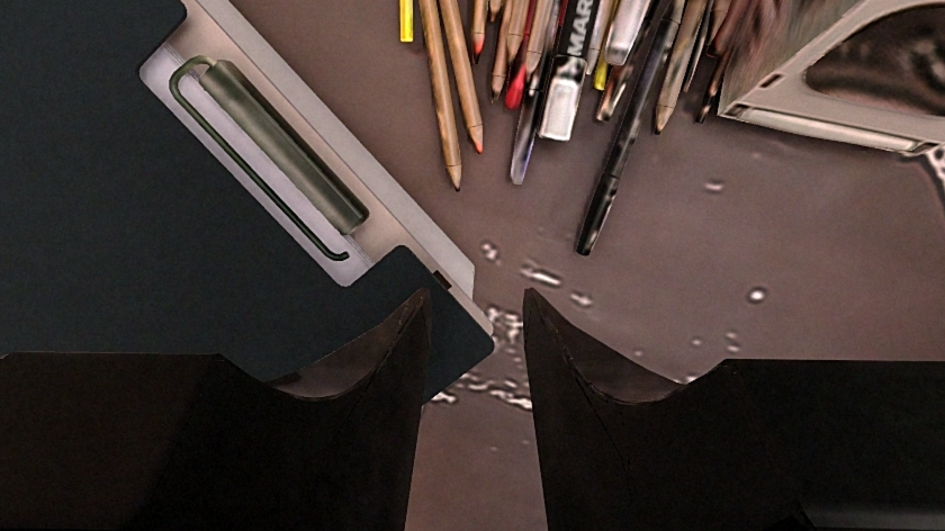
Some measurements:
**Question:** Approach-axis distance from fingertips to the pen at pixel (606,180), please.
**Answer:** 105 mm

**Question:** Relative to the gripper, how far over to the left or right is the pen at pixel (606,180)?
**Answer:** 69 mm to the right

